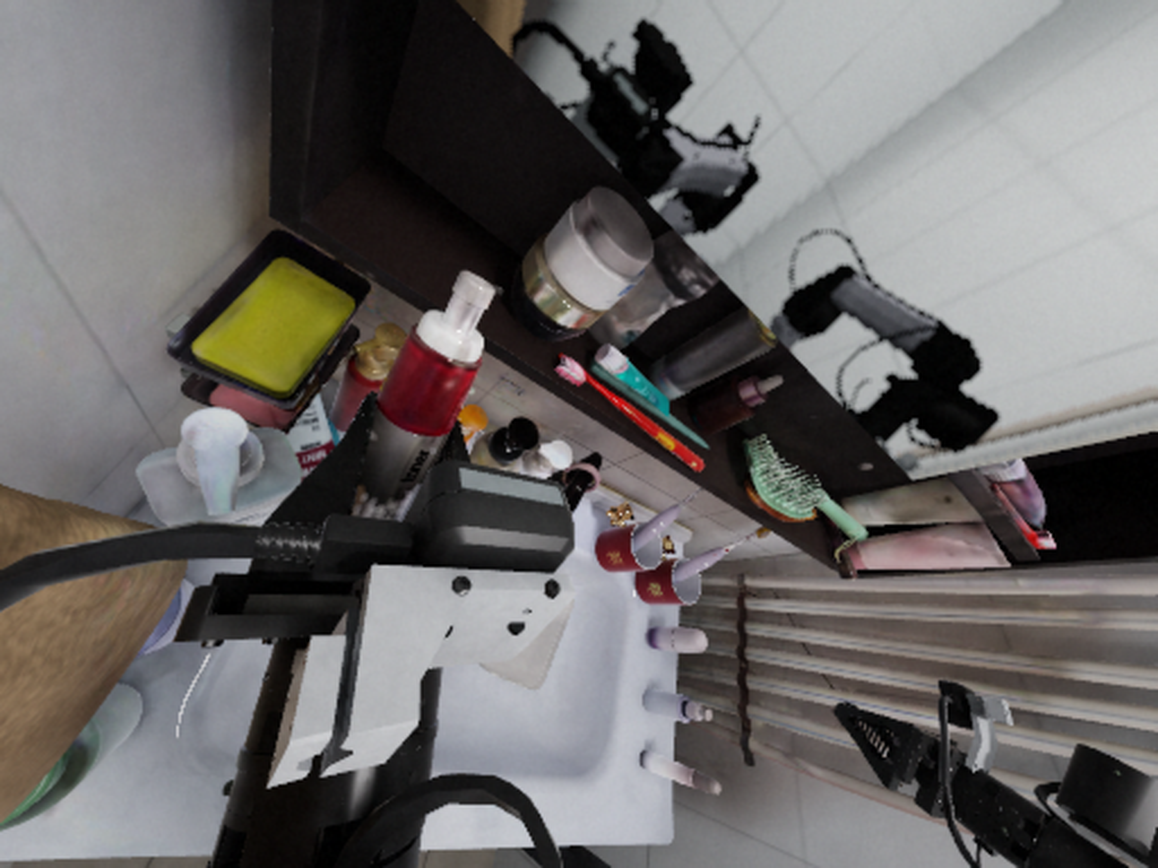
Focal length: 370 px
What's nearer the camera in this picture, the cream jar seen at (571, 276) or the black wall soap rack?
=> The cream jar.
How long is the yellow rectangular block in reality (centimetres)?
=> 10.7 centimeters.
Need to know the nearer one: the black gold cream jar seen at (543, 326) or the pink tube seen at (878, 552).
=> The black gold cream jar.
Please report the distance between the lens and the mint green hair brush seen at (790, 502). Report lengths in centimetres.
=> 44.5 centimeters.
